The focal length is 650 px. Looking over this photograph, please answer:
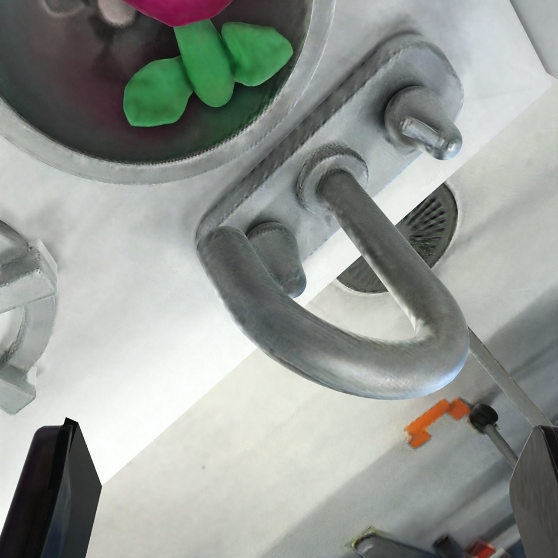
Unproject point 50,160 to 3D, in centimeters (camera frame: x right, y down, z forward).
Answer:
(-10.1, -5.2, 28.8)

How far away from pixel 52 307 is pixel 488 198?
851 mm

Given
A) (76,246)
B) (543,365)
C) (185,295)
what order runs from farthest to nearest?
(543,365) → (185,295) → (76,246)

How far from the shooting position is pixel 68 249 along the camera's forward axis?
32.1cm

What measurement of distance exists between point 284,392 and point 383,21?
2.998ft

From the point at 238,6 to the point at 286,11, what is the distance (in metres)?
0.027

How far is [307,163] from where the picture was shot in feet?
1.048

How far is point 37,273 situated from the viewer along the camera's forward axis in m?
0.295

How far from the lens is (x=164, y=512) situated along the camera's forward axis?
1.255 metres

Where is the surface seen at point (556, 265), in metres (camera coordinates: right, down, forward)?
(0.510, -0.025, 1.204)

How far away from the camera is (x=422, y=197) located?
14.95 inches

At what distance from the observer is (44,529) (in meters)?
0.096

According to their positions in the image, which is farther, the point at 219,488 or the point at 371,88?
the point at 219,488

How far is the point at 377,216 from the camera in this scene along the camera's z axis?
29.1cm

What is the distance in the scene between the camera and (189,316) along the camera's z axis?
374mm

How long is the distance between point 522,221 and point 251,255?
0.974m

